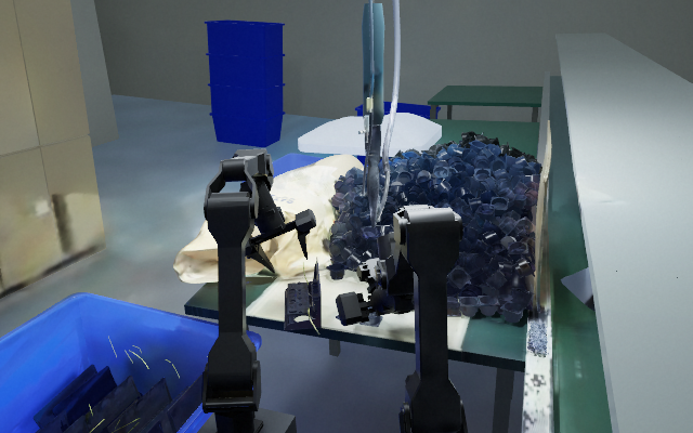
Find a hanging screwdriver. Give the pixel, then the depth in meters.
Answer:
(371, 110), 1.053 meters

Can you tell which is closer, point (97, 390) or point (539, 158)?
point (97, 390)

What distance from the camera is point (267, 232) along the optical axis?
3.830ft

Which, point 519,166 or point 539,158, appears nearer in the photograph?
point 519,166

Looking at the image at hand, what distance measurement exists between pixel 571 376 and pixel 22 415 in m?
1.247

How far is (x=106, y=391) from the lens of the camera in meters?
1.380

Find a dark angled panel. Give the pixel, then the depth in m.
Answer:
(311, 287), 1.286 m

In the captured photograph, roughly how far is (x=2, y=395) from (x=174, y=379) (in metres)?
0.378

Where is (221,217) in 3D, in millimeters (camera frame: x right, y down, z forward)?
(-201, 1, 881)

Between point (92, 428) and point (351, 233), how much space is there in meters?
0.760

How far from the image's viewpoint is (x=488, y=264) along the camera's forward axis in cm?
128.1

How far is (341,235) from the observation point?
147.8 cm

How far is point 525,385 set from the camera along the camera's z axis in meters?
0.983

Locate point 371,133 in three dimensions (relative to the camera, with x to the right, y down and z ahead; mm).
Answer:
(50, -162, 1072)

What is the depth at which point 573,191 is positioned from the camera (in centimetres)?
211.9

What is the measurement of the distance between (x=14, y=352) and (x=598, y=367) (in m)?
1.278

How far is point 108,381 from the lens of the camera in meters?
1.391

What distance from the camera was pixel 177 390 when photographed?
1.423m

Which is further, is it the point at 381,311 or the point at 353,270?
the point at 353,270
